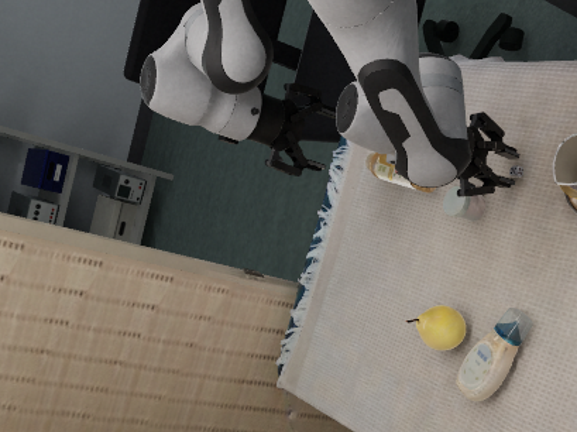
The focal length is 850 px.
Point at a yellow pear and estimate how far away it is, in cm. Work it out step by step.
Pixel: (436, 325)
Edges: (426, 310), (458, 345)
Size in the image = sqrt((458 - 426)^2 + (345 - 310)^2) = 47 px
True size: about 7.9 cm
Distance = focal length * true size / size in the image = 850 * 7.9 / 47 = 142.9 cm
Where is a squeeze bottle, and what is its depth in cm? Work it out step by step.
Pixel: (493, 367)
Edges: (465, 395), (507, 336)
Size in the image = sqrt((507 - 465)^2 + (395 - 336)^2) = 72 px
True size: about 11.9 cm
Distance = focal length * true size / size in the image = 850 * 11.9 / 72 = 140.5 cm
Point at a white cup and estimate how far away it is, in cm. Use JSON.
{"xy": [576, 164], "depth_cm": 124.3}
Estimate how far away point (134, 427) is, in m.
1.865
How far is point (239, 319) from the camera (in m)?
1.886
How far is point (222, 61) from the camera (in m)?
1.146
